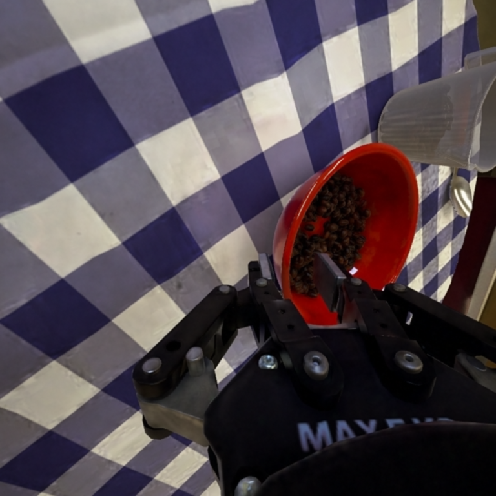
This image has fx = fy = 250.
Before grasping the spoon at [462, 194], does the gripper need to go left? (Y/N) N
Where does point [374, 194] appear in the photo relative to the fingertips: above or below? above
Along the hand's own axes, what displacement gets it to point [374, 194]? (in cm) 9.8 centimeters right / 3.1 centimeters up / 9.3 centimeters forward
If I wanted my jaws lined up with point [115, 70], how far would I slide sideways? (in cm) 10.0 centimeters left
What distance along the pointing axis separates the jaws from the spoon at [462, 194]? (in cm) 21.6 centimeters
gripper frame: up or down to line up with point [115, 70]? up
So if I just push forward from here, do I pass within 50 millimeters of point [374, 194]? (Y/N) N
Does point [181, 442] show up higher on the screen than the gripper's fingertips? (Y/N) N
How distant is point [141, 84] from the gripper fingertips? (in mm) 141 millimeters
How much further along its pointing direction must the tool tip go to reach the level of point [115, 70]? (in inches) 0.5 inches
